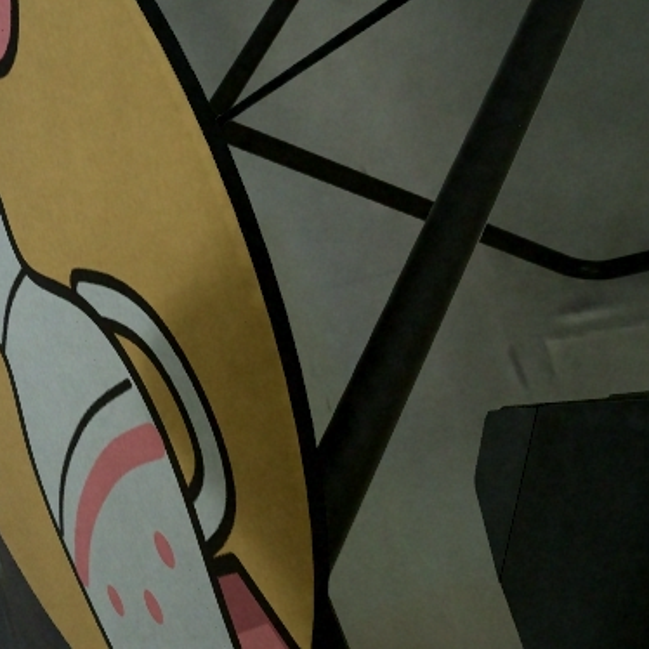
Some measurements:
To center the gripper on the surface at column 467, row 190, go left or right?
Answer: right
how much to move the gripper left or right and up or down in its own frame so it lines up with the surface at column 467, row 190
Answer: 8.1 centimeters to the right, 9.0 centimeters down
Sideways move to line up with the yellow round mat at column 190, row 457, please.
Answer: 0.5 centimeters to the left
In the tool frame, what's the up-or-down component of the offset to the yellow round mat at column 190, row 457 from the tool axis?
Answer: 1.6 centimeters down
